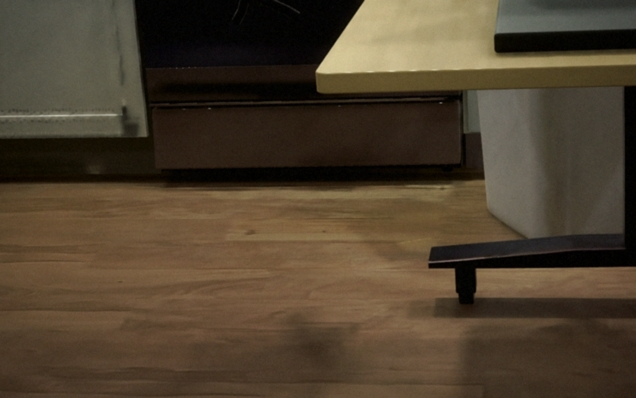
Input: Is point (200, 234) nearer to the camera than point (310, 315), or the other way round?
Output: point (310, 315)
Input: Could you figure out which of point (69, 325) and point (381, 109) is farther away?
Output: point (381, 109)
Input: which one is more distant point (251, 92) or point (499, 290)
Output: point (251, 92)
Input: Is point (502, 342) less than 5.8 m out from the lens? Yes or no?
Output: Yes
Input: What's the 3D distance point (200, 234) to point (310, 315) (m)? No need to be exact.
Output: 0.5
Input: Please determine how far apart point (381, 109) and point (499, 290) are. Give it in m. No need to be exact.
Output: 0.7
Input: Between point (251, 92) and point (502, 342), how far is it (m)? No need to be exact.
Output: 1.1
